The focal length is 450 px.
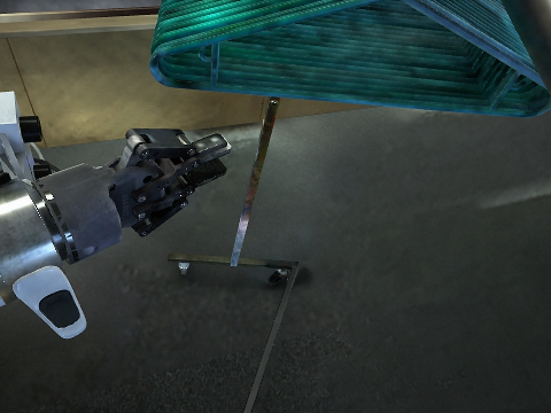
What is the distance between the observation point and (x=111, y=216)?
35.0 cm

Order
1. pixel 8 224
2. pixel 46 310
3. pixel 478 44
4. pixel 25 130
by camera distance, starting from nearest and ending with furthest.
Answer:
pixel 8 224, pixel 46 310, pixel 25 130, pixel 478 44

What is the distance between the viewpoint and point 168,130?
378 mm

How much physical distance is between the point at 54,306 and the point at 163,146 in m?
0.150

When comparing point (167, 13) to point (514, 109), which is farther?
point (514, 109)

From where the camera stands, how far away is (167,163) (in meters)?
0.394

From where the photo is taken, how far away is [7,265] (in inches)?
11.96

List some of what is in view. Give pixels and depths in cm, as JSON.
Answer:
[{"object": "green hanger", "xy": [325, 96], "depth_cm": 46.1}]

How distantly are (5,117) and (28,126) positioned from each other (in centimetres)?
2.1

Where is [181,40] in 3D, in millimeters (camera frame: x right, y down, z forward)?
(-87, -154, 411)

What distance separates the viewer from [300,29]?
522mm

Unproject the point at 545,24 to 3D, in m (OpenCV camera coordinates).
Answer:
(0.110, -0.074, 0.189)

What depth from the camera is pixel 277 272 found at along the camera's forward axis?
1808 mm

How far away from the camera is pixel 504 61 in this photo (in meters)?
0.434

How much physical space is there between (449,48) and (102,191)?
1.411 ft

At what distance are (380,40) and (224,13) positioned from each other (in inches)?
8.09

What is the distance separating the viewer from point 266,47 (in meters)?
0.490

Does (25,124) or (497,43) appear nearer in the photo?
(25,124)
